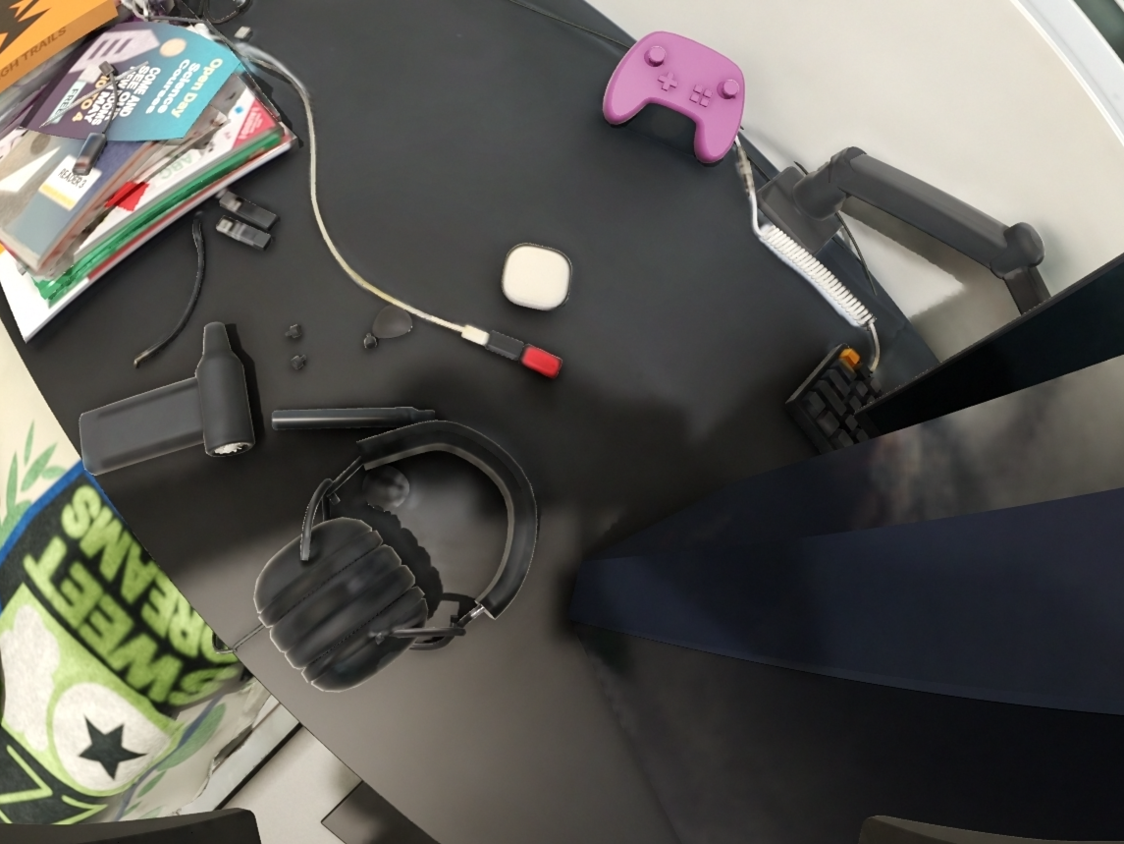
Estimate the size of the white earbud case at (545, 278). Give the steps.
Physical size ≈ 5.8 cm
Edges: (503, 270), (570, 283)
Size in the image = √((570 - 503)² + (283 - 270)²) = 68 px
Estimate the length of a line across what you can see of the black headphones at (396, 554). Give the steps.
Physical size ≈ 14.6 cm
Edges: (349, 466), (445, 646)
Size in the image = √((445 - 349)² + (646 - 466)²) = 204 px
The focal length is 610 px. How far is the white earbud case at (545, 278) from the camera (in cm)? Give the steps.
Depth = focal length × physical size / size in the image = 610 × 5.8 / 68 = 52.0 cm
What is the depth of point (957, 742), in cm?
12.7
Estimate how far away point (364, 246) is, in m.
0.482
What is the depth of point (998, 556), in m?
0.121
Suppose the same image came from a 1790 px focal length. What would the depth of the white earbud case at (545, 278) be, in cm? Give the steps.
Depth = focal length × physical size / size in the image = 1790 × 5.8 / 68 = 152.7 cm
